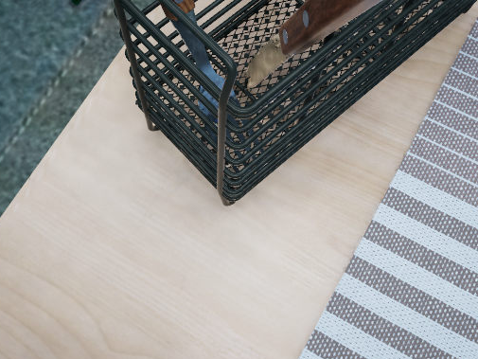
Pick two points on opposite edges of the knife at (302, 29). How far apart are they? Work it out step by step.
Actual size: about 1.4 cm
Endpoints: (292, 14), (313, 44)
Size in pixels = sqrt((313 - 292)^2 + (44 - 14)^2) = 37 px
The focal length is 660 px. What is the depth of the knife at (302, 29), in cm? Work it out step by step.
Depth = focal length * actual size / size in pixels = 660 * 1.4 / 37 = 25.0 cm
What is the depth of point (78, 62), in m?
1.20
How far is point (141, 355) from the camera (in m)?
0.33
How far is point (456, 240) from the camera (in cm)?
34.6
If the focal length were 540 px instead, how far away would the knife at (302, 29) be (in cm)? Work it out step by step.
Depth = focal length * actual size / size in pixels = 540 * 1.4 / 37 = 20.4 cm
